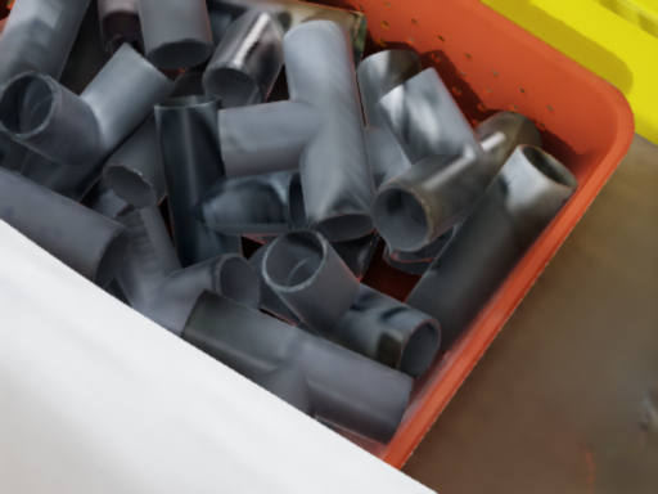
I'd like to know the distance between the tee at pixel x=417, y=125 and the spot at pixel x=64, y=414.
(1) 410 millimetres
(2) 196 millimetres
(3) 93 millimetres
(2) 196 millimetres
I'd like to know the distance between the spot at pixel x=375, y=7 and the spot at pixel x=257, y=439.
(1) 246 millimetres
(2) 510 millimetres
(1) 246 millimetres
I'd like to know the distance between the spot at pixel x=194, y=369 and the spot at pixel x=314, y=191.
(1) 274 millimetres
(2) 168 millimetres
(2) 168 millimetres
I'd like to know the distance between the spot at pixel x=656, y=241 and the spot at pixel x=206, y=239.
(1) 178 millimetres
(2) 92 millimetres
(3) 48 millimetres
(1) 178 millimetres
